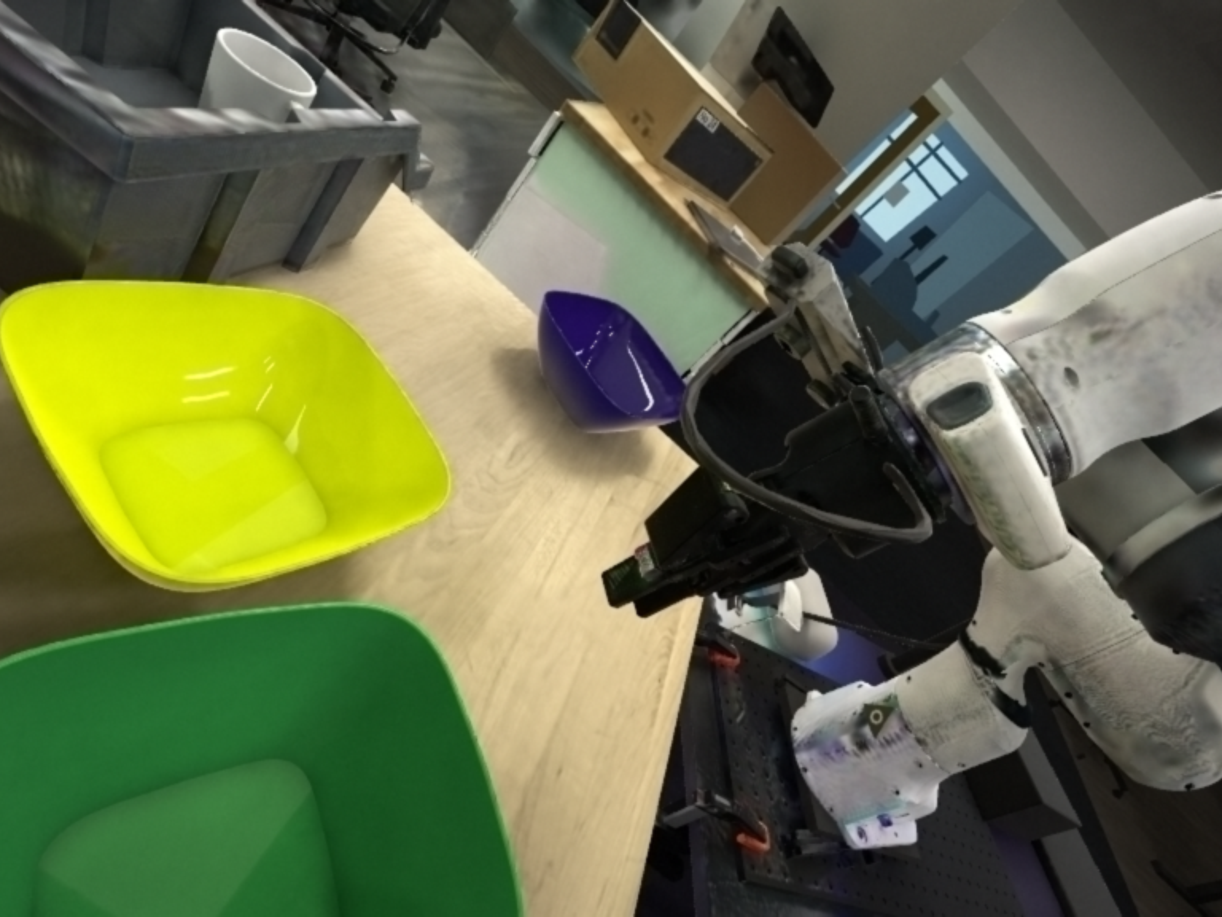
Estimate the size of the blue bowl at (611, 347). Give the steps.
Real size ≈ 19.7 cm
Edges: (550, 291), (646, 428)
Size in pixels = √((646 - 550)² + (428 - 291)²) = 167 px
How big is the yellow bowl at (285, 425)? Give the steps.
Real size ≈ 19.6 cm
Edges: (59, 479), (364, 340)
Size in pixels = √((364 - 59)² + (479 - 340)²) = 335 px
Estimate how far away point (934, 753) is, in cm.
64.6
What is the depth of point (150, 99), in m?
0.56
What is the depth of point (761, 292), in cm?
184.4
